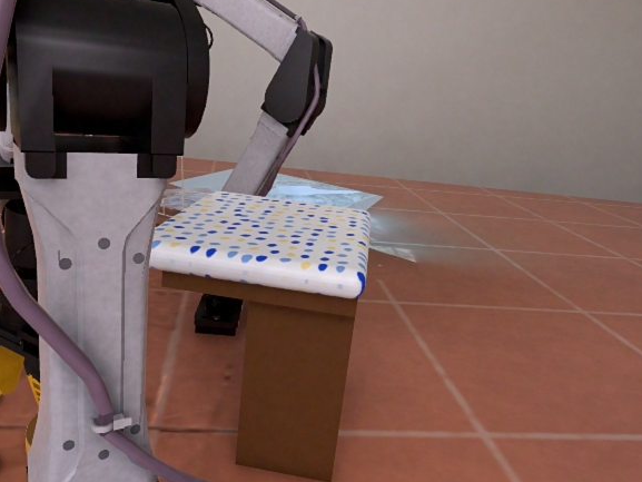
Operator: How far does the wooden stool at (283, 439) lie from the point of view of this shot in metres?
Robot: The camera sees the wooden stool at (283, 439) at a depth of 0.553m.
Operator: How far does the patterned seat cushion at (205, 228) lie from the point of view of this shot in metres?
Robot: The camera sees the patterned seat cushion at (205, 228) at a depth of 0.545m.
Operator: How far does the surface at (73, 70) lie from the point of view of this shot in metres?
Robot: The camera sees the surface at (73, 70) at a depth of 0.206m.
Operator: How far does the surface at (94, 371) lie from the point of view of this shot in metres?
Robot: The camera sees the surface at (94, 371) at a depth of 0.238m.
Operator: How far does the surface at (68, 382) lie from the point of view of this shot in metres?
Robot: The camera sees the surface at (68, 382) at a depth of 0.249m.
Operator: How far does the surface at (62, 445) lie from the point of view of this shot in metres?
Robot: The camera sees the surface at (62, 445) at a depth of 0.257m.
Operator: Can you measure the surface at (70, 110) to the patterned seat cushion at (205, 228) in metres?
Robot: The estimated distance from the patterned seat cushion at (205, 228) to the surface at (70, 110) is 0.333m.
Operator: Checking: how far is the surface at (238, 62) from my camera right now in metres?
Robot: The camera is separated from the surface at (238, 62) by 2.265m.
